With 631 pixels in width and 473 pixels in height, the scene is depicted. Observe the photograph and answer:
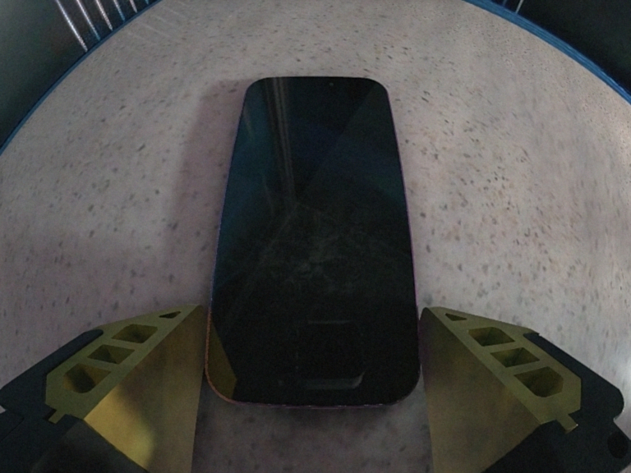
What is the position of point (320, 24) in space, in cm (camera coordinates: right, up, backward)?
(0.4, 15.0, -17.5)

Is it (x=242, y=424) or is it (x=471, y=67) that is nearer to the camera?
(x=242, y=424)

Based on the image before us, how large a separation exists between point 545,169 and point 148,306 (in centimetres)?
20.6

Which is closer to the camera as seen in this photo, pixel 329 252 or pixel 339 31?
pixel 329 252

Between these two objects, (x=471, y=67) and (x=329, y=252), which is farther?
(x=471, y=67)

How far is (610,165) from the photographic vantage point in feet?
0.442

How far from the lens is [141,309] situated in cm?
10.3

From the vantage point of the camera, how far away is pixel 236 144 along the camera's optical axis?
4.75 inches

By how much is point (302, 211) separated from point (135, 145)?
0.102 m

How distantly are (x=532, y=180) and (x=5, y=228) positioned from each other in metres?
0.310

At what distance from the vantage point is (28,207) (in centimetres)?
12.2

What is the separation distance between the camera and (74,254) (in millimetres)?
111

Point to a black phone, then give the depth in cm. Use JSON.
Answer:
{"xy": [319, 181], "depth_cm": 11.3}

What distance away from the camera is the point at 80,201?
4.79 inches

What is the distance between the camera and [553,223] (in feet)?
0.383

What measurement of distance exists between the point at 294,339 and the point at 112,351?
5.5cm

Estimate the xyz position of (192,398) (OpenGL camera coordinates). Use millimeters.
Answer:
(-39, -51, -79)

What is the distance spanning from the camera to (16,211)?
0.121m
